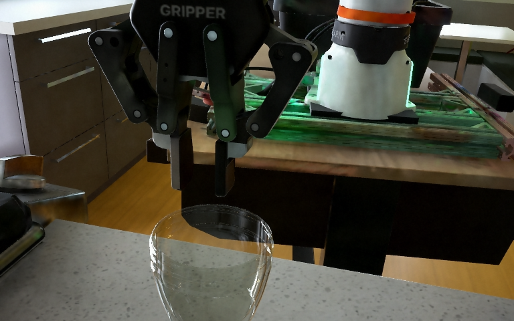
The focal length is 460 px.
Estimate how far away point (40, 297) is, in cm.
34.5
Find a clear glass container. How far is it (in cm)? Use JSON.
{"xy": [230, 247], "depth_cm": 36.6}
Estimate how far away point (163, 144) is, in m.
0.29
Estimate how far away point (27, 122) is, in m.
1.64
